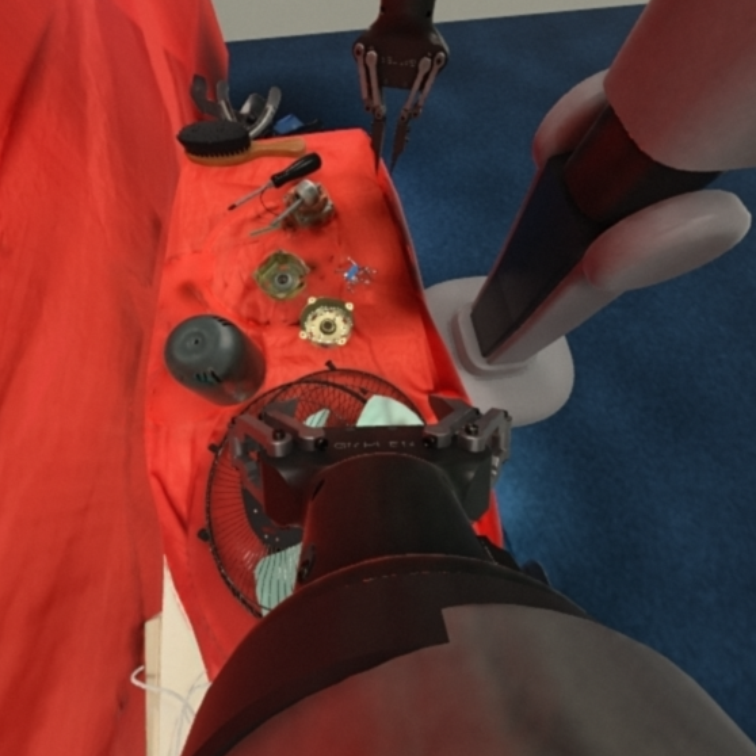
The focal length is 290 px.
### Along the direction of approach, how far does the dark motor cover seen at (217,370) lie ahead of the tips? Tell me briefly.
Estimated 11 cm.

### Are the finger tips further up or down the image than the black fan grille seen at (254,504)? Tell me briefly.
In the image, the finger tips appear further up.

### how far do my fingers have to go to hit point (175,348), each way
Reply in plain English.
About 22 cm to the left, 2 cm up and 12 cm forward.

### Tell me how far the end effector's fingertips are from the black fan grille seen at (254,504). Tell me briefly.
Approximately 20 cm.

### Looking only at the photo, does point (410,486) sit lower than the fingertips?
Yes.

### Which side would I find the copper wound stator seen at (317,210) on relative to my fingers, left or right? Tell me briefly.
Left for the copper wound stator seen at (317,210).

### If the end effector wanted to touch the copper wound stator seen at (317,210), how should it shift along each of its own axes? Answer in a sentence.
In the end effector's own frame, reaching the copper wound stator seen at (317,210) takes a move of 6 cm to the left, 23 cm up and 31 cm forward.

